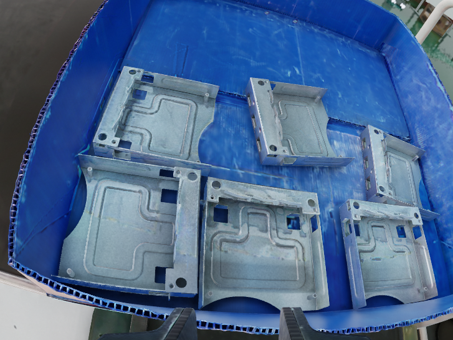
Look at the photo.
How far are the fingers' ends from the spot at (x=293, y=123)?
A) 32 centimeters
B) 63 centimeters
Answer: A
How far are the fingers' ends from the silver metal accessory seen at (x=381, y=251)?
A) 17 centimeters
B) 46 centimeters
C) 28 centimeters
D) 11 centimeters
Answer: C
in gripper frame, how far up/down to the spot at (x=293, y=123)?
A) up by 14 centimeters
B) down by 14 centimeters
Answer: A
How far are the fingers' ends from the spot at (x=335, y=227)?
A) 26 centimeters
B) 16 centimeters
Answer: A
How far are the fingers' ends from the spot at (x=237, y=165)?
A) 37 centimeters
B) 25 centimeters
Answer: B
